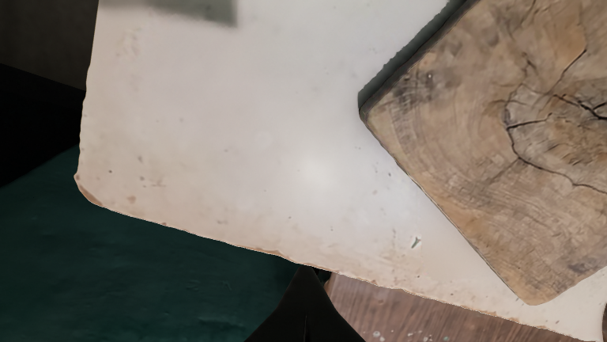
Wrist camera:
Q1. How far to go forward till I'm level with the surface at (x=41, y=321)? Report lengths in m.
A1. 0.179 m

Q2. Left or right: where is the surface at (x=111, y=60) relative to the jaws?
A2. left

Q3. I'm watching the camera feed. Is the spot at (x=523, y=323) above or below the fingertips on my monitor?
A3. below

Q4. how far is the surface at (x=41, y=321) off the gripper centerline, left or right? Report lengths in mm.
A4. 305 mm left

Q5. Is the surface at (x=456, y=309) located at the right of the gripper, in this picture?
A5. yes

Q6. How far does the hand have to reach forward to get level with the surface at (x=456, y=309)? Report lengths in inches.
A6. 7.6 in

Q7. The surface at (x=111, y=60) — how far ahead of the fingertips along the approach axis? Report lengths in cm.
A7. 16.2 cm

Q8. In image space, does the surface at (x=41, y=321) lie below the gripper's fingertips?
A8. yes

